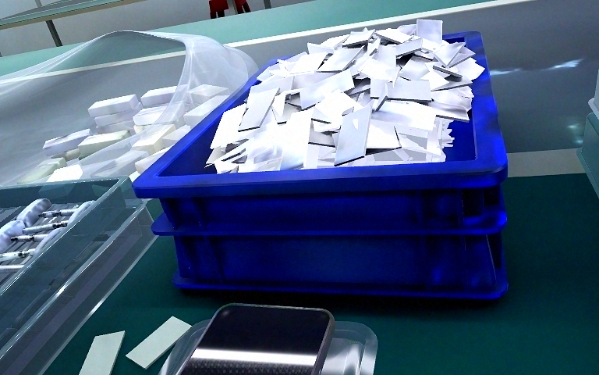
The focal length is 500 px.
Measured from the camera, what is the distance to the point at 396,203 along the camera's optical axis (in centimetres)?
28.0

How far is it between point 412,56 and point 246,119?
12.6cm

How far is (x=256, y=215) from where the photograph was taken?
313 mm

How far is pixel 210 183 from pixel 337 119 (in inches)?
3.41

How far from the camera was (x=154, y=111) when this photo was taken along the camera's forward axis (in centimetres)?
62.5

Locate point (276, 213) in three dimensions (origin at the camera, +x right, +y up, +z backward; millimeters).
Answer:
(-14, -16, -308)

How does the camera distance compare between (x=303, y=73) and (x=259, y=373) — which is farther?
(x=303, y=73)

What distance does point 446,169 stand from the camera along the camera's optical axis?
25.4 centimetres

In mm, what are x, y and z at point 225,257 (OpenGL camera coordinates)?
(-50, -47, -336)

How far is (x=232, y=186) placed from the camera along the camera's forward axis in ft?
0.96

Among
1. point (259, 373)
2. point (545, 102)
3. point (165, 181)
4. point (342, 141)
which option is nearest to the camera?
point (259, 373)

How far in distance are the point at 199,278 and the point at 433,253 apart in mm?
162

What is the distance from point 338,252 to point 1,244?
10.53 inches

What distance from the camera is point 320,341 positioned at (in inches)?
10.75

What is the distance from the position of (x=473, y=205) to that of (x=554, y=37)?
0.54 metres

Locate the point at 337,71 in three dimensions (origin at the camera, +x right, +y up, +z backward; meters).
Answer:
(0.026, 0.080, -0.344)

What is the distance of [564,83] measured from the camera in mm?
546

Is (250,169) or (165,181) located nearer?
(165,181)

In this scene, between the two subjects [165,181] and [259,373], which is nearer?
[259,373]

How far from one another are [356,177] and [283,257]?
0.279ft

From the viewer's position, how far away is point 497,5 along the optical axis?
3.011 feet

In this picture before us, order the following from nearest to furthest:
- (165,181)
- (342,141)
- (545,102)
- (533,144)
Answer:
(342,141), (165,181), (533,144), (545,102)

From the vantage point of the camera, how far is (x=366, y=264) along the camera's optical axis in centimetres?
30.4
